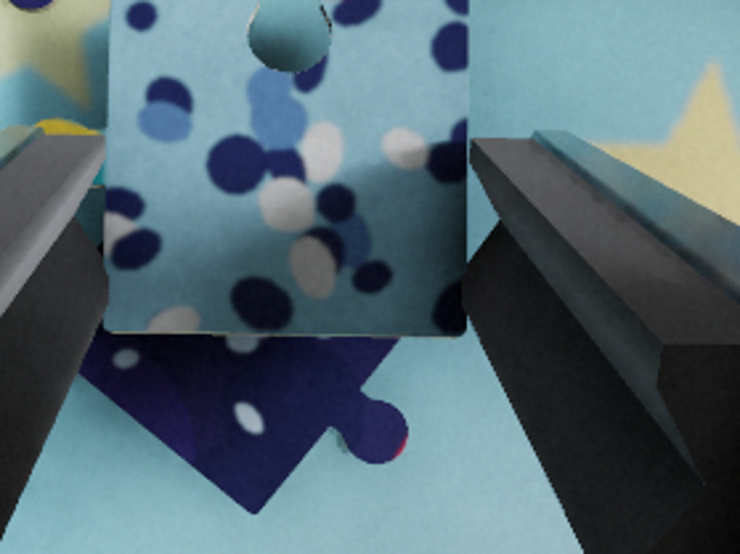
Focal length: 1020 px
Prompt: Please compare the spot at 624,409 and the spot at 160,245 and say which is nearer to the camera.
Response: the spot at 624,409

Prompt: How far is the spot at 269,327 from me, looking through this camera (inches)? A rough figure will do.
Response: 5 inches

Prompt: Estimate the distance between the camera and the spot at 216,481. Use inches. A rough figure will do.
Response: 6 inches

Prompt: Tell me the distance from the camera to the spot at 67,30. Use inches. A rough figure will do.
Response: 6 inches

Prompt: What's the distance from my viewpoint to the spot at 59,359 (inches)? A rough figure will do.
Response: 4 inches

Prompt: Can you tell how far the spot at 401,353 is from the camera (inches)? A rough figure will do.
Response: 6 inches

